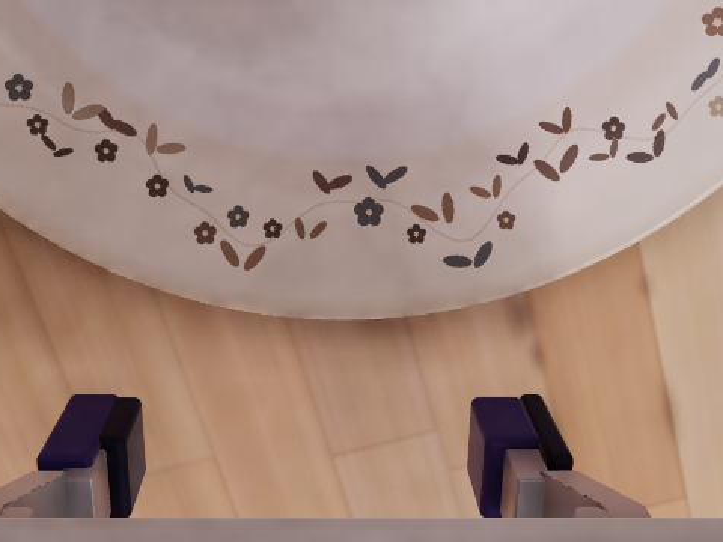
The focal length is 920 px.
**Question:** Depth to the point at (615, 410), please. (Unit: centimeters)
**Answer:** Around 27.0 cm

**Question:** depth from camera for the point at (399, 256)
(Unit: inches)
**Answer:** Around 9.0 in

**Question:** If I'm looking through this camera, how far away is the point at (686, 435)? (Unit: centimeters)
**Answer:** Around 27.3 cm

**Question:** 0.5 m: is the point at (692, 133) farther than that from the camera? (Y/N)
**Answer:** N

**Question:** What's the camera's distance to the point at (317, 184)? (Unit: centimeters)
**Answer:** Around 22.8 cm

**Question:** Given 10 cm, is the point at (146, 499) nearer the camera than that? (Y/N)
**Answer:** N

